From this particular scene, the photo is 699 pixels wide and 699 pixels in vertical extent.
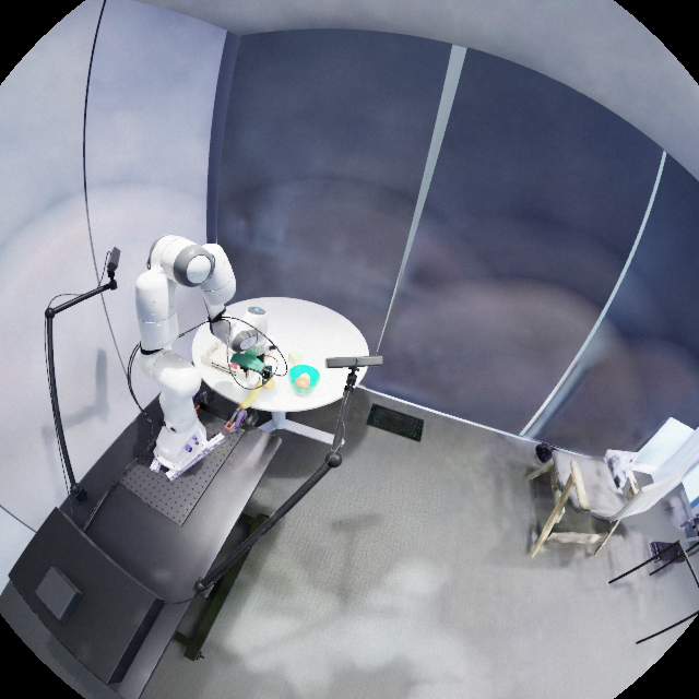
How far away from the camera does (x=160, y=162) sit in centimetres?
127.5

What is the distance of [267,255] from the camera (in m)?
2.118

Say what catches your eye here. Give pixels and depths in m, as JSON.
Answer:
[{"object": "armchair", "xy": [580, 494], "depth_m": 1.321}, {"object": "green bowl", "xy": [312, 372], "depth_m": 1.422}]

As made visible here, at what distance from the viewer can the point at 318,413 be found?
2249mm

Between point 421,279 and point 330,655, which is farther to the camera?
point 421,279

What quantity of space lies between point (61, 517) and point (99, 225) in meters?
1.339

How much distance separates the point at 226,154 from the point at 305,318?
1.355 meters

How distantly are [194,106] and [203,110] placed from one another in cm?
9.3

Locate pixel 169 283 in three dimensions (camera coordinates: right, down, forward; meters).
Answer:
(-0.443, -0.163, 0.642)

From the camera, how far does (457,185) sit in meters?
1.499

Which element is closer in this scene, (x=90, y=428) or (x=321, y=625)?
(x=321, y=625)

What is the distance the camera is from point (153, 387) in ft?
6.352

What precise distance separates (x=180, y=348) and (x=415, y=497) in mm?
2076

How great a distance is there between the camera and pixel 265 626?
1.019 metres

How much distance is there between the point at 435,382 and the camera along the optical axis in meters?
2.321

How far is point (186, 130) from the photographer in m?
1.325

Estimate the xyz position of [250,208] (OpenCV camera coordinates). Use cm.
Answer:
(-71.2, -101.9, 193.4)

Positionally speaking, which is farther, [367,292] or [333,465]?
[367,292]
